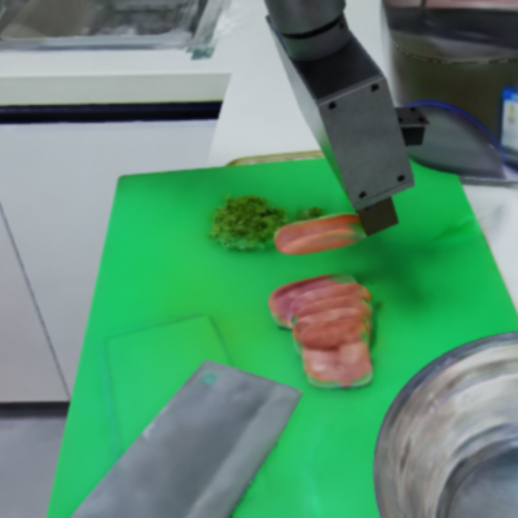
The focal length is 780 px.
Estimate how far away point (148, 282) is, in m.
0.670
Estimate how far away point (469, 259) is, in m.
0.684
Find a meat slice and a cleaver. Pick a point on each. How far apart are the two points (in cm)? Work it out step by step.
Meat slice: pixel (324, 377), depth ≈ 57.1 cm
Cleaver: pixel (197, 429), depth ≈ 54.0 cm
Difference in the image plane ≈ 9.2 cm
Depth difference = 57.1 - 54.0 = 3.1 cm
Total distance = √(difference in the image plane² + depth difference²) = √(9.2² + 3.1²) = 9.7 cm
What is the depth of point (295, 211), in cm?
74.8
